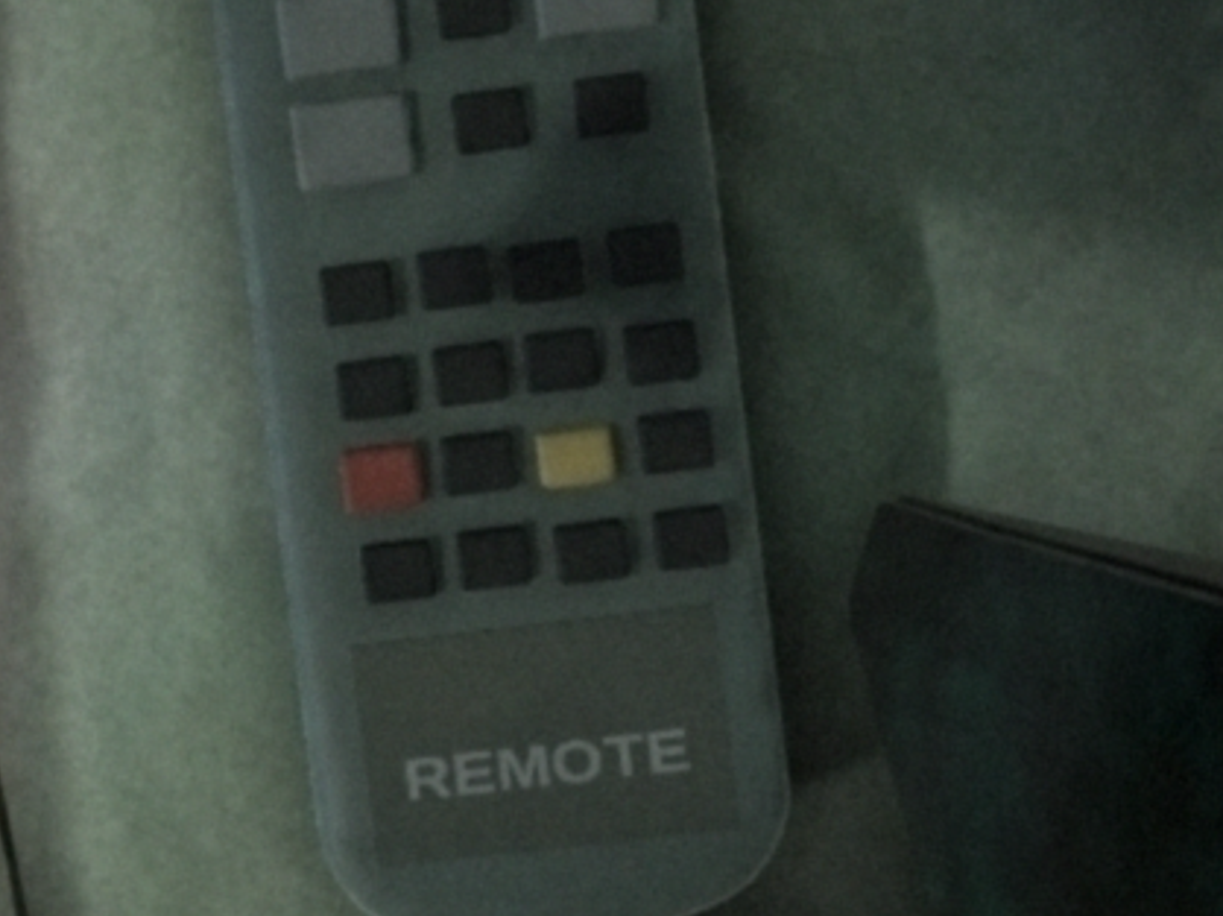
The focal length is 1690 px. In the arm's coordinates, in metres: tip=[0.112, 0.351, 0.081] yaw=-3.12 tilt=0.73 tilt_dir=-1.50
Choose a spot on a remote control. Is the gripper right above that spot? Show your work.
Remote control: pixel (574, 235)
Going straight down, the gripper lands at: (401, 495)
Offset right in the image ≈ 0.017 m
Offset up in the image ≈ 0.024 m
Image right, in the arm's axes = (cos(yaw), sin(yaw)) = (cos(-3.12), sin(-3.12)) = (-1.000, -0.022)
Image up, in the arm's axes = (-sin(yaw), cos(yaw)) = (0.022, -1.000)
Move = offset right × image right + offset up × image up = 0.017 × (-1.000, -0.022) + 0.024 × (0.022, -1.000) = (-0.016, -0.024) m
New position = tip + move = (0.112, 0.351) + (-0.016, -0.024) = (0.096, 0.327) m
Distance to move = √((-0.016)² + (-0.024)²) = 0.029 m
Lined up (within 0.02 m)? 0.029 ≥ 0.02, so no
